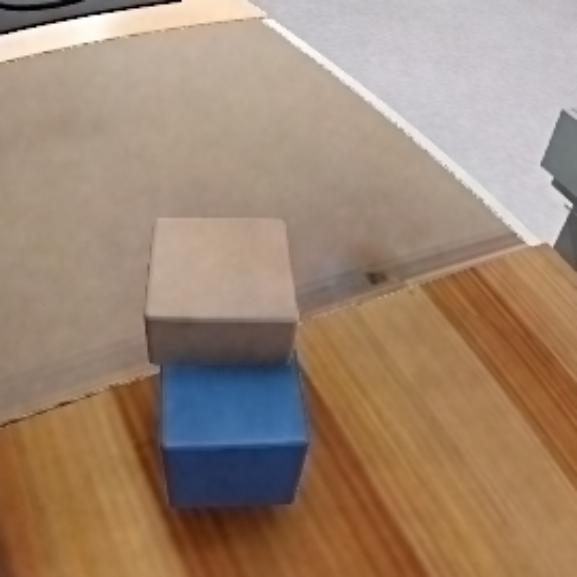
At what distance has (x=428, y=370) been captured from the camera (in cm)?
20.0

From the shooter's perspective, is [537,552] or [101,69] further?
[101,69]

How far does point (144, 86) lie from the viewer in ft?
1.059

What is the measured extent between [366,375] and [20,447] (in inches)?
4.27

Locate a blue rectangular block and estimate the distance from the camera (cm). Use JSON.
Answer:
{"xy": [259, 454], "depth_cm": 11.3}

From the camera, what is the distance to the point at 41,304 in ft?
0.668

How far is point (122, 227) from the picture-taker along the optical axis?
0.236 meters

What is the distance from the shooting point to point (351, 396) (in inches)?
7.45

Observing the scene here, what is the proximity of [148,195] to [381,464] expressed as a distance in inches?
5.75

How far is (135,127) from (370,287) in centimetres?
14.5

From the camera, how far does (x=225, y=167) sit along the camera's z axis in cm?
27.1

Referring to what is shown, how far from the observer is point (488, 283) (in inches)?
9.25

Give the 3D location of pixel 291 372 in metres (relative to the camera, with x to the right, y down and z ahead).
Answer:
(0.001, 0.017, 0.123)

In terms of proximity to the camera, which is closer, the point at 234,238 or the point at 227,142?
the point at 234,238

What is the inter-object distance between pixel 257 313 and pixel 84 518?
0.270 ft

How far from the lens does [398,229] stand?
0.827ft

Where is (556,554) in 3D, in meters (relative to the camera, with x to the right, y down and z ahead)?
(0.079, 0.074, 0.157)

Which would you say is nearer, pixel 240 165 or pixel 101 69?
pixel 240 165
